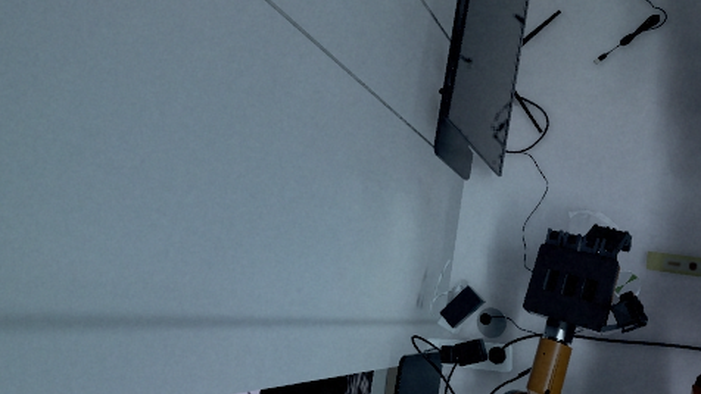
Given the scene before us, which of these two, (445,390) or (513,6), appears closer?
(513,6)

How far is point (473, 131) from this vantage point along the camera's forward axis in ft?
3.040

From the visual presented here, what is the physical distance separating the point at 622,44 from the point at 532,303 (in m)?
0.727

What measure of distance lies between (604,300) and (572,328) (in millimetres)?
66

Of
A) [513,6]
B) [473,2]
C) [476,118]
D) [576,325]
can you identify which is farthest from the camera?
[513,6]

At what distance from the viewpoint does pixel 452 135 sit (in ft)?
3.674

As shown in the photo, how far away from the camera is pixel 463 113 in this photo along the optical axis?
870mm

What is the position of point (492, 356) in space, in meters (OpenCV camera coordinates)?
(0.318, 0.353, 1.091)

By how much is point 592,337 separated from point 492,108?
527mm

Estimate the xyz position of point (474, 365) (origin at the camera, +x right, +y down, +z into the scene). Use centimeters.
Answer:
(28.8, 38.4, 112.7)

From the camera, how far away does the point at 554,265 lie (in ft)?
2.653

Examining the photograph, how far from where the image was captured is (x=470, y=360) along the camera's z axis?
3.590 feet

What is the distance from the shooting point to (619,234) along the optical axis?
803 mm

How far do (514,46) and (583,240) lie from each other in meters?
0.524

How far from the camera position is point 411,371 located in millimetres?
1017

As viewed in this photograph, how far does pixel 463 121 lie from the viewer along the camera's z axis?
0.874 meters

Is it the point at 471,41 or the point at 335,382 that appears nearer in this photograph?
the point at 471,41

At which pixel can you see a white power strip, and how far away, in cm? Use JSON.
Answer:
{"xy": [488, 359], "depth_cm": 111.6}

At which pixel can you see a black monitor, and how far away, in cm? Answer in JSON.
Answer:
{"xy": [482, 110], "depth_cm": 96.0}
